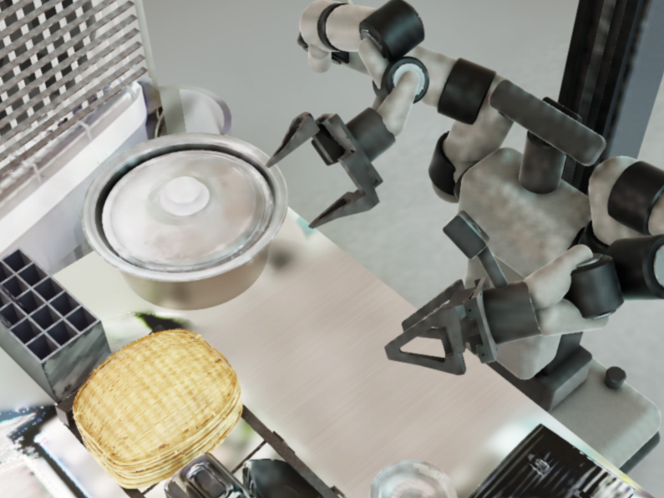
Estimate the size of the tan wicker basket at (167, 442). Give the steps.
Real size ≈ 18.5 cm
Edges: (92, 445), (214, 347)
Apparent size = √((214 − 92)² + (445 − 347)²) = 156 px
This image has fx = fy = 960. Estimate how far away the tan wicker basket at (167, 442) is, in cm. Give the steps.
Distance = focal length × real size ÷ apparent size = 960 × 18.5 ÷ 156 = 113.8 cm
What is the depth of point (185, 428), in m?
1.09
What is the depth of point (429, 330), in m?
1.03
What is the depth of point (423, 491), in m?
1.13
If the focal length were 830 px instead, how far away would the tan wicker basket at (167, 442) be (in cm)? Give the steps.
Distance = focal length × real size ÷ apparent size = 830 × 18.5 ÷ 156 = 98.4 cm
